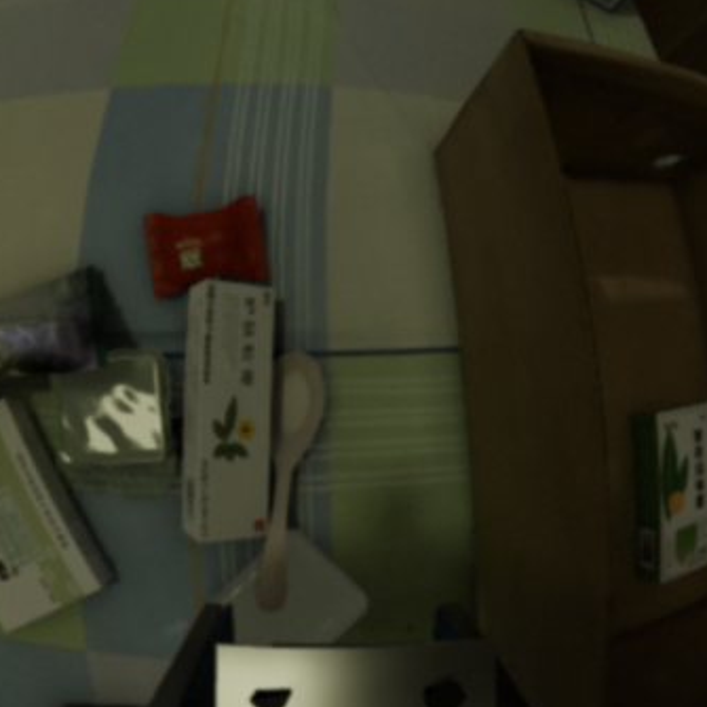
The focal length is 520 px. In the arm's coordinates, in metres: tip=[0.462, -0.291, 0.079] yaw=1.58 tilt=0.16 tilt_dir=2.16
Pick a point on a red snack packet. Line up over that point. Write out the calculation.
Red snack packet: pixel (199, 260)
Spot straight below the gripper: (302, 551)
Gap right in the picture ≈ -0.056 m
Gap up in the picture ≈ 0.150 m
Picture right, in the arm's axes = (cos(yaw), sin(yaw)) = (cos(1.58), sin(1.58)) = (-0.009, 1.000)
Picture up, in the arm's axes = (-sin(yaw), cos(yaw)) = (-1.000, -0.009)
Move = gap right × picture right + gap up × picture up = -0.056 × (-0.009, 1.000) + 0.150 × (-1.000, -0.009) = (-0.149, -0.057) m
Target = tip + move = (0.462, -0.291) + (-0.149, -0.057) = (0.313, -0.348) m
Distance to move = √((-0.149)² + (-0.057)²) = 0.160 m
Lined up to begin with (within 0.02 m)? 0.160 ≥ 0.02, so no
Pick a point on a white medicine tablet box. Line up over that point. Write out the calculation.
White medicine tablet box: pixel (7, 480)
Spot straight below the gripper: (302, 551)
Gap right in the picture ≈ -0.158 m
Gap up in the picture ≈ 0.030 m
Picture right, in the arm's axes = (cos(yaw), sin(yaw)) = (cos(1.58), sin(1.58)) = (-0.009, 1.000)
Picture up, in the arm's axes = (-sin(yaw), cos(yaw)) = (-1.000, -0.009)
Move = gap right × picture right + gap up × picture up = -0.158 × (-0.009, 1.000) + 0.030 × (-1.000, -0.009) = (-0.029, -0.158) m
Target = tip + move = (0.462, -0.291) + (-0.029, -0.158) = (0.433, -0.449) m
Distance to move = √((-0.029)² + (-0.158)²) = 0.161 m
Lined up to begin with (within 0.02 m)? 0.161 ≥ 0.02, so no
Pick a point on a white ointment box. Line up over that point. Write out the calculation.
White ointment box: pixel (231, 406)
Spot straight below the gripper: (302, 551)
Gap right in the picture ≈ -0.035 m
Gap up in the picture ≈ 0.073 m
Picture right, in the arm's axes = (cos(yaw), sin(yaw)) = (cos(1.58), sin(1.58)) = (-0.009, 1.000)
Picture up, in the arm's axes = (-sin(yaw), cos(yaw)) = (-1.000, -0.009)
Move = gap right × picture right + gap up × picture up = -0.035 × (-0.009, 1.000) + 0.073 × (-1.000, -0.009) = (-0.073, -0.036) m
Target = tip + move = (0.462, -0.291) + (-0.073, -0.036) = (0.389, -0.327) m
Distance to move = √((-0.073)² + (-0.036)²) = 0.081 m
Lined up to begin with (within 0.02 m)? 0.081 ≥ 0.02, so no
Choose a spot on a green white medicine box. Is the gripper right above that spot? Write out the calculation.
Green white medicine box: pixel (665, 467)
Spot straight below the gripper: (302, 551)
Gap right in the picture ≈ 0.222 m
Gap up in the picture ≈ 0.031 m
Picture right, in the arm's axes = (cos(yaw), sin(yaw)) = (cos(1.58), sin(1.58)) = (-0.009, 1.000)
Picture up, in the arm's axes = (-sin(yaw), cos(yaw)) = (-1.000, -0.009)
Move = gap right × picture right + gap up × picture up = 0.222 × (-0.009, 1.000) + 0.031 × (-1.000, -0.009) = (-0.033, 0.222) m
Target = tip + move = (0.462, -0.291) + (-0.033, 0.222) = (0.429, -0.069) m
Distance to move = √((-0.033)² + 0.222²) = 0.224 m
Lined up (within 0.02 m)? 0.224 ≥ 0.02, so no
